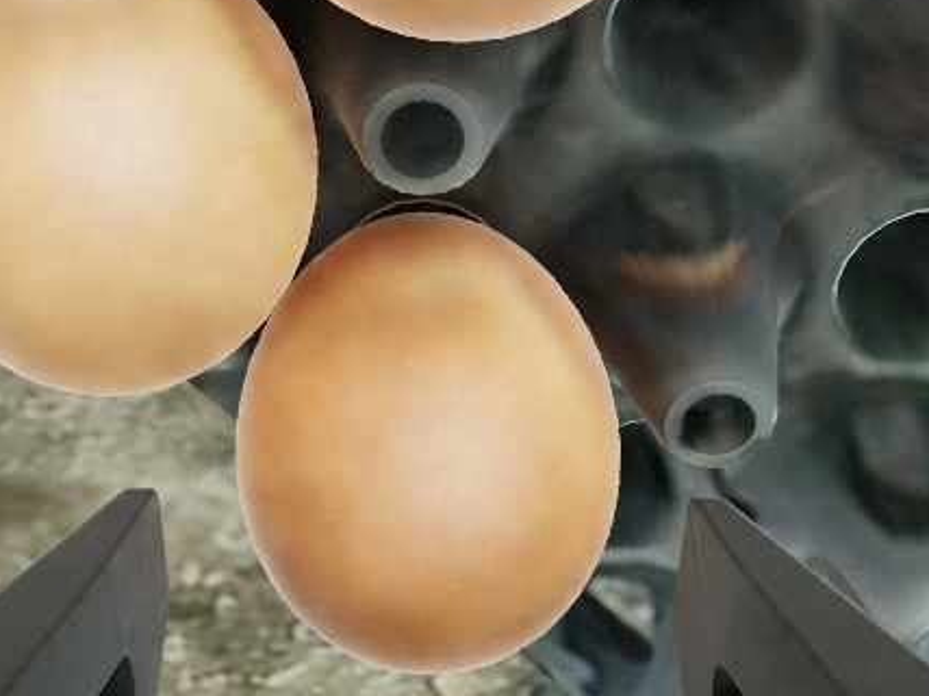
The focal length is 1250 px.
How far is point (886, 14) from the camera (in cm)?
13.4
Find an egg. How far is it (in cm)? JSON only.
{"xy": [450, 504], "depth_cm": 11.0}
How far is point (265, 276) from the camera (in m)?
0.107
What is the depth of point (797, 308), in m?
0.155
